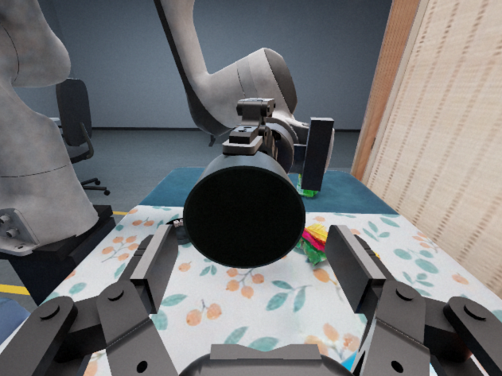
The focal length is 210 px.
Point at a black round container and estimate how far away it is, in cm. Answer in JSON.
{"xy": [244, 194], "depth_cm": 19.6}
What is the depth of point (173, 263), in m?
0.11
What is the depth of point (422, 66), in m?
0.58
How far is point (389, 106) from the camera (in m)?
0.69
